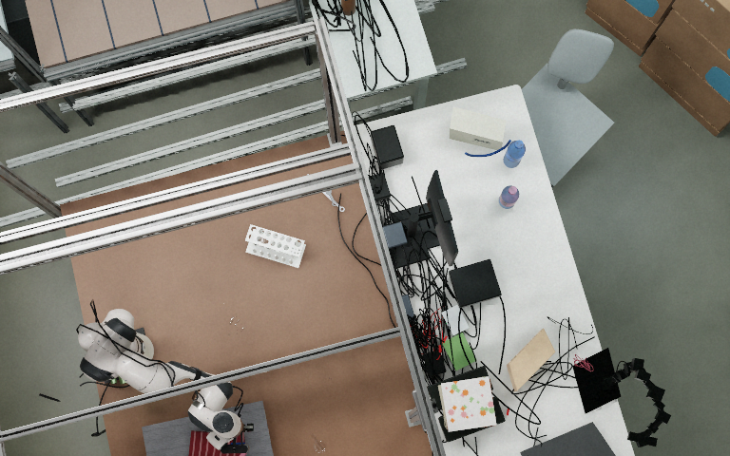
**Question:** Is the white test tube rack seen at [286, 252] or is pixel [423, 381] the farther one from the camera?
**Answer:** the white test tube rack seen at [286, 252]

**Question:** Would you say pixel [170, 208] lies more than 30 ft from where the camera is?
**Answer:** no

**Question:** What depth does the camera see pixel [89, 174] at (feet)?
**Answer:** 16.7 ft

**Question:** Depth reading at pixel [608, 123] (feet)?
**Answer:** 15.0 ft

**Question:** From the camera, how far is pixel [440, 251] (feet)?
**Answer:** 14.1 ft

